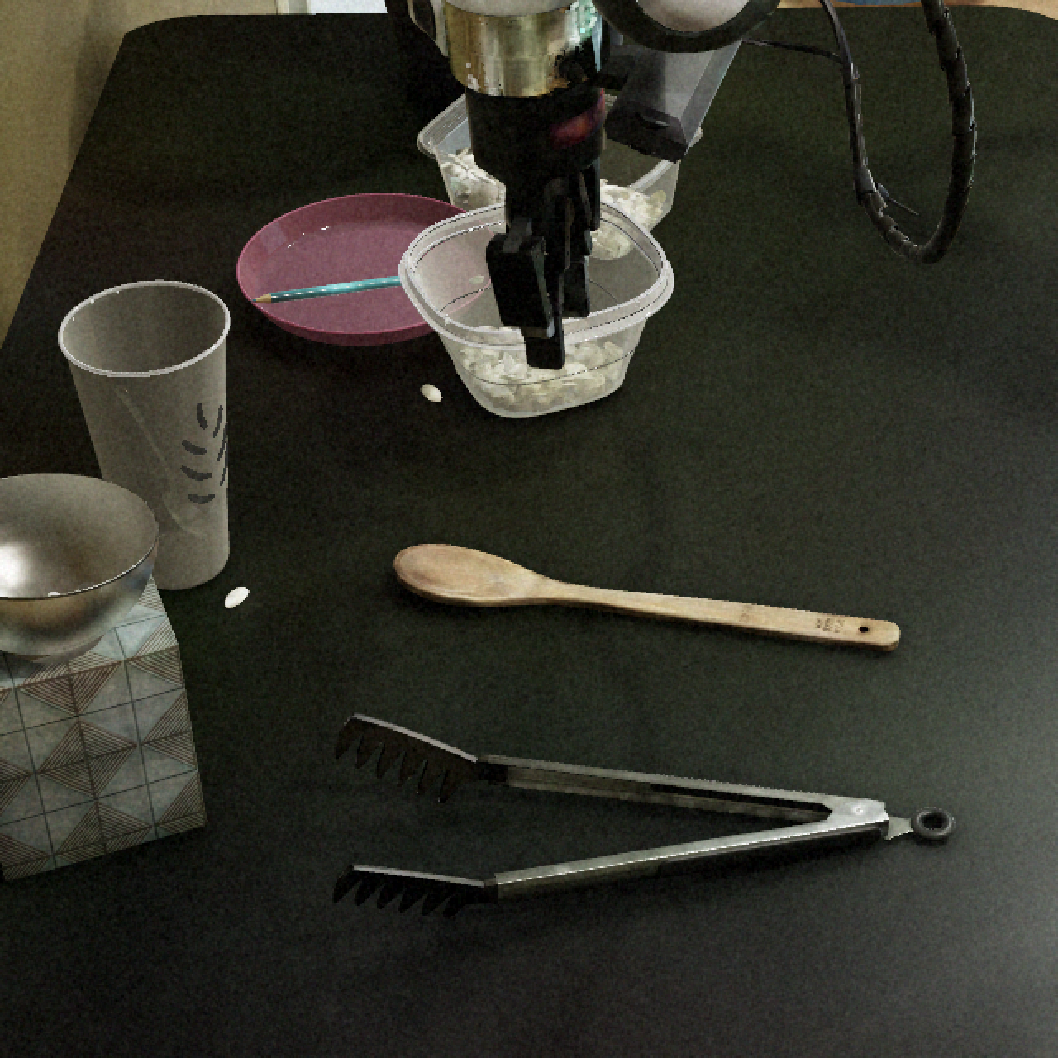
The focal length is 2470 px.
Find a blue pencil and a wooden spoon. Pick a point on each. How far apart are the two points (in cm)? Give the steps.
Blue pencil: pixel (268, 300), depth ≈ 170.0 cm
Wooden spoon: pixel (432, 566), depth ≈ 148.6 cm
Difference in the image plane ≈ 21.7 cm
Depth difference = 170.0 - 148.6 = 21.4 cm
Distance = √(difference in the image plane² + depth difference²) = √(21.7² + 21.4²) = 30.5 cm
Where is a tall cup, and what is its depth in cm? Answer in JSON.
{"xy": [151, 420], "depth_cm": 139.3}
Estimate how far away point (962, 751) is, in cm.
135.4
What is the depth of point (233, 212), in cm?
184.0
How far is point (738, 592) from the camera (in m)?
1.47
